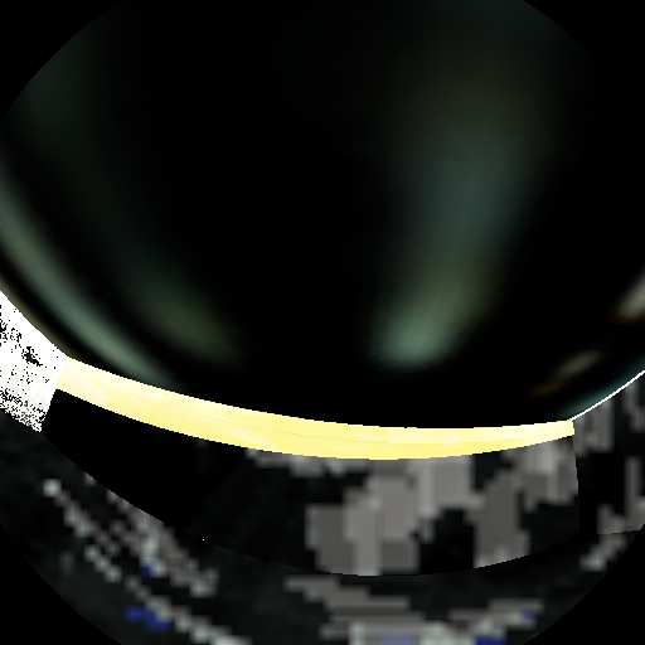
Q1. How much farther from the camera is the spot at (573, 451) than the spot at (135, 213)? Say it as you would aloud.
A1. Three hundred seventy millimetres

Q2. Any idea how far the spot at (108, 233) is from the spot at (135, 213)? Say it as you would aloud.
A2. Eighty-six millimetres

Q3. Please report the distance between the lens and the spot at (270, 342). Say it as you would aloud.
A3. Four hundred sixty-one millimetres

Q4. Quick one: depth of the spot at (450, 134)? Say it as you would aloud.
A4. One hundred fifty-seven millimetres

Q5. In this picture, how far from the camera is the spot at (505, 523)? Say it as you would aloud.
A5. Five hundred forty-nine millimetres

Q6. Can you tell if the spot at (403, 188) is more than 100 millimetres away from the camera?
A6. Yep

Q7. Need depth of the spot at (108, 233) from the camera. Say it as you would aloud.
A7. Two hundred eighty-seven millimetres

